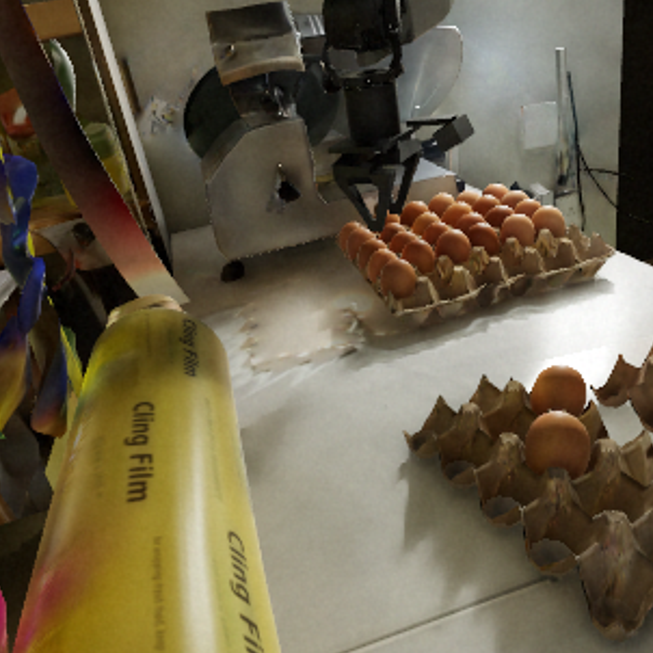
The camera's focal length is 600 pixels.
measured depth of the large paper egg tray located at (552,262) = 73.2 cm.
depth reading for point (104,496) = 31.0 cm.
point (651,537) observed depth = 37.8 cm.
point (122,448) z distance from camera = 34.4 cm.
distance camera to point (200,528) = 30.0 cm.
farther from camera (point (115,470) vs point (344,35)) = Point (344,35).
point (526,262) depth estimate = 72.4 cm.
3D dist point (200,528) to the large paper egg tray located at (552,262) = 57.8 cm.
